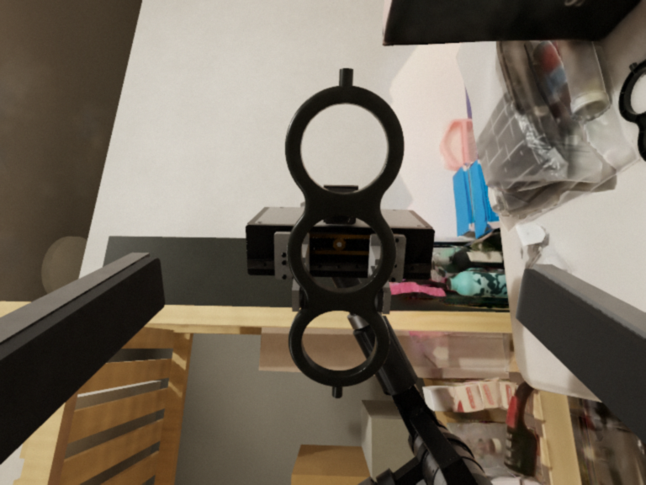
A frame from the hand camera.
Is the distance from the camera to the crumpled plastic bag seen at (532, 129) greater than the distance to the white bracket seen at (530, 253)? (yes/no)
no

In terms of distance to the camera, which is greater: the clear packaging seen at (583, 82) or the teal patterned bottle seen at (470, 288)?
the teal patterned bottle

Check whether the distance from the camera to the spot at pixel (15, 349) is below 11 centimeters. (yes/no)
yes

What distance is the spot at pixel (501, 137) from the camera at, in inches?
19.5 inches

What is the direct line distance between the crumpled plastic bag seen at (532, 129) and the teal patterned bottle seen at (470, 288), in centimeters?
52.8 centimeters

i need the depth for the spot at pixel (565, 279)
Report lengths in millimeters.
70 millimeters

